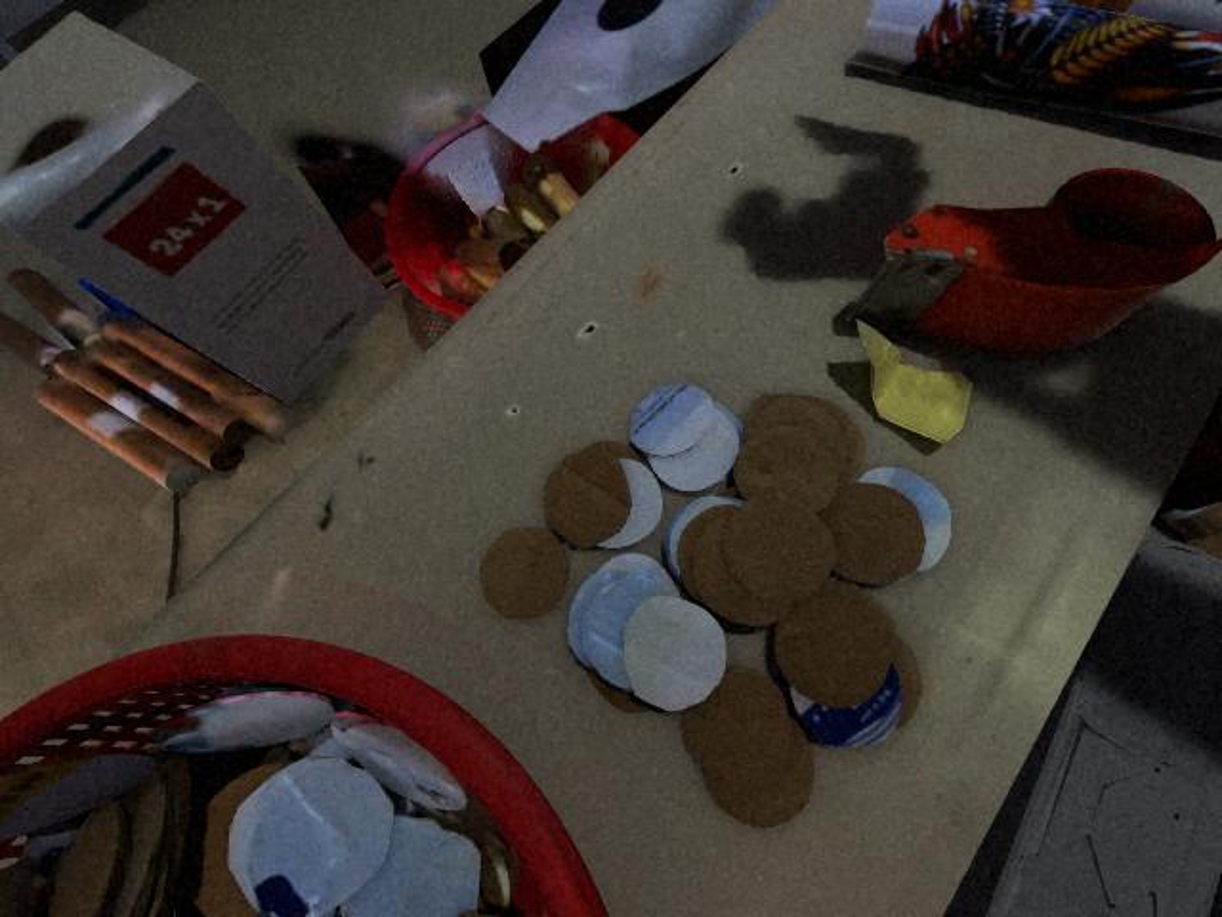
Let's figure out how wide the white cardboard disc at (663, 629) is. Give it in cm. 5.0
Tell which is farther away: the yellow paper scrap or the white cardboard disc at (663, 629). yellow paper scrap
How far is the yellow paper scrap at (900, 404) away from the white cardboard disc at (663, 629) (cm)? 19.1
